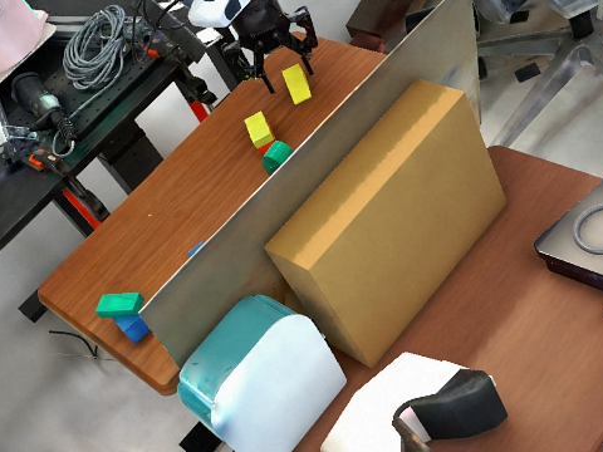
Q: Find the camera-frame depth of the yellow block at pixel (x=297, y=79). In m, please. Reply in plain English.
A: From the look of it, the yellow block at pixel (x=297, y=79) is 1.45 m from the camera.
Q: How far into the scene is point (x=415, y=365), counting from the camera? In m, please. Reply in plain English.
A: Point (x=415, y=365) lies at roughly 1.09 m from the camera.
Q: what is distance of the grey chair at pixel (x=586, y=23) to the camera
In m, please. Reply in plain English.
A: The distance from the camera to the grey chair at pixel (x=586, y=23) is 2.10 m.
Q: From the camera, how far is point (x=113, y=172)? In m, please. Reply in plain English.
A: The estimated depth of point (x=113, y=172) from the camera is 1.67 m.
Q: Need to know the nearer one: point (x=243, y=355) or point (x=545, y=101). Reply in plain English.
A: Between point (x=243, y=355) and point (x=545, y=101), the lens is nearest to point (x=243, y=355).
